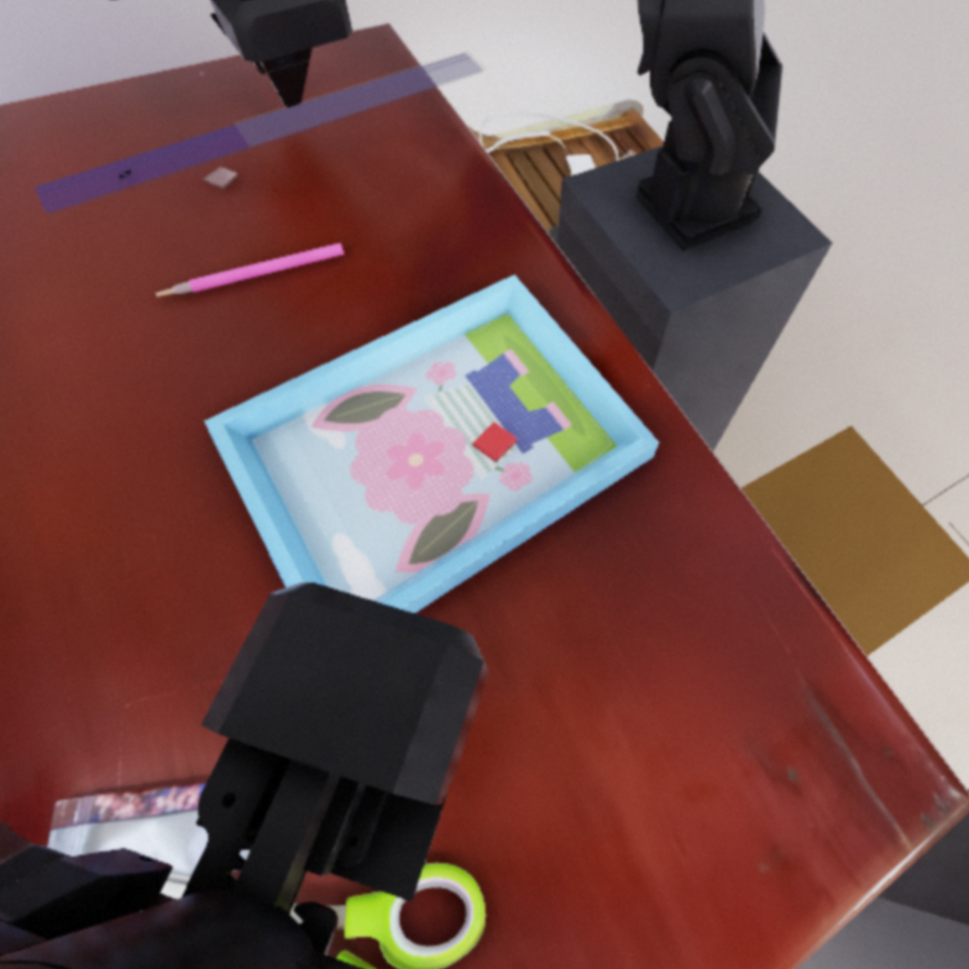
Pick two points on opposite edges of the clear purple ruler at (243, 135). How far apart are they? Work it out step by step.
True size ≈ 32.2 cm
Endpoints: (40, 201), (476, 60)
Size in the image = √((476 − 40)² + (201 − 60)²) = 458 px
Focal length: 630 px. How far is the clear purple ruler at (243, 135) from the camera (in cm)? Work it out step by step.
Depth = focal length × true size / size in the image = 630 × 32.2 / 458 = 44.3 cm
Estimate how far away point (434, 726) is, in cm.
15.2
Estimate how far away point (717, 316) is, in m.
0.440
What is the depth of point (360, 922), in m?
0.227
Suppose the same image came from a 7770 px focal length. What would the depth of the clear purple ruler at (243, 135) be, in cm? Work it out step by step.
Depth = focal length × true size / size in the image = 7770 × 32.2 / 458 = 546.3 cm
